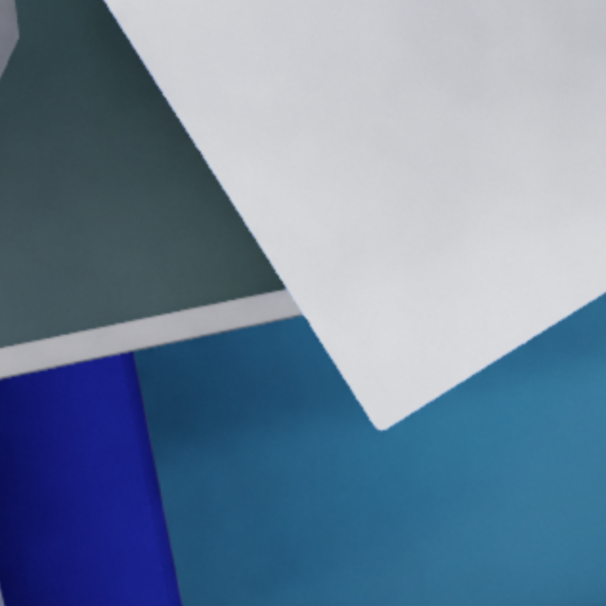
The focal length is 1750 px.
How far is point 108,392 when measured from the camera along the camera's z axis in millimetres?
573

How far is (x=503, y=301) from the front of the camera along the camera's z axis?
0.223m

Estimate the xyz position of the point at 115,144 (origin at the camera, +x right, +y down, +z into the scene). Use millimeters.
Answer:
(-23, -19, 213)

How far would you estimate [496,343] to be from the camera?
224mm

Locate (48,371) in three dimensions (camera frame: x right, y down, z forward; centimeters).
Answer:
(-8.2, 2.2, 56.9)

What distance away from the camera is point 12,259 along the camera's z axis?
0.212m

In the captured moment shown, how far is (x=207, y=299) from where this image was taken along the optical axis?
217mm

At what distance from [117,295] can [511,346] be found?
0.166 feet

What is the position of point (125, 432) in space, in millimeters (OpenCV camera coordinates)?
(-58, 42, 575)

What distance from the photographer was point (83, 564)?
1.889 feet

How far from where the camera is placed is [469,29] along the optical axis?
0.219 metres

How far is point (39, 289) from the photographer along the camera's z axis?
0.698 ft

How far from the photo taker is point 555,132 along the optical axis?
0.222 m
